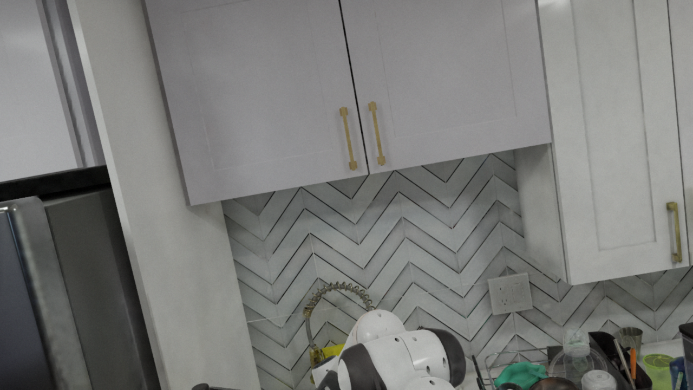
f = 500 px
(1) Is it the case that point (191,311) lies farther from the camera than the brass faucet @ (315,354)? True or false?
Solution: False
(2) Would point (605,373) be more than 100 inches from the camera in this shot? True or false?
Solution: False
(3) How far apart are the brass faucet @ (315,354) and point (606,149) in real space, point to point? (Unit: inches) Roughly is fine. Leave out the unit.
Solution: 39
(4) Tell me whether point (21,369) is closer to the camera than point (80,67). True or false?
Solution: True
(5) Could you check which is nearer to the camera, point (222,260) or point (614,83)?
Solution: point (614,83)
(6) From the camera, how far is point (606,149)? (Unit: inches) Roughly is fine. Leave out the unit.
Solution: 47
